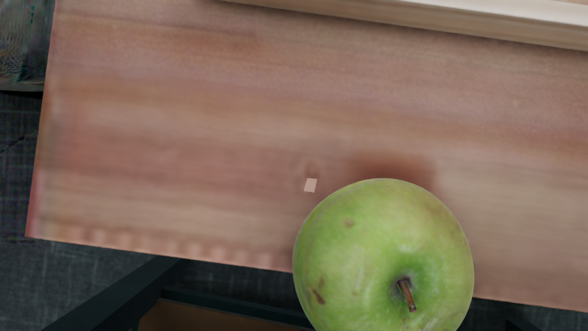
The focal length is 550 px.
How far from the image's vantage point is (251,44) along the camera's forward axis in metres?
0.253

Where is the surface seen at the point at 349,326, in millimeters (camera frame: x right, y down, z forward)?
(19, 56, 191)

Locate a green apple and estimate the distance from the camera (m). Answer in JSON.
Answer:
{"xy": [379, 224], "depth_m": 0.191}

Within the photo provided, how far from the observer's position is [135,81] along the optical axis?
0.254 meters

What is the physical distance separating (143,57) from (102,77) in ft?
0.070

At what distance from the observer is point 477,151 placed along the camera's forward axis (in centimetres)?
25.2

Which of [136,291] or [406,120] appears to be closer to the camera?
[406,120]

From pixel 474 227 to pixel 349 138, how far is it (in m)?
0.070

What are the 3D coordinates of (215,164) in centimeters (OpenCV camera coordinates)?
(-3.6, -0.1, 25.3)

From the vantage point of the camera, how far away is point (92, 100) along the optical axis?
0.254 meters

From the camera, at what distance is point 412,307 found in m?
0.185

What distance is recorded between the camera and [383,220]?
19.2 cm

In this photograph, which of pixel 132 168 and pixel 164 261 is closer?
pixel 132 168

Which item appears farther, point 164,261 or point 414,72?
point 164,261

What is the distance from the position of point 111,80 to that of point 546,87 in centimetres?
19.9

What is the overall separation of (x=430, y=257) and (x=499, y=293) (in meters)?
0.081

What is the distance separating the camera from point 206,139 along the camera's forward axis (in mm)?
253

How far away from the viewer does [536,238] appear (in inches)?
9.91
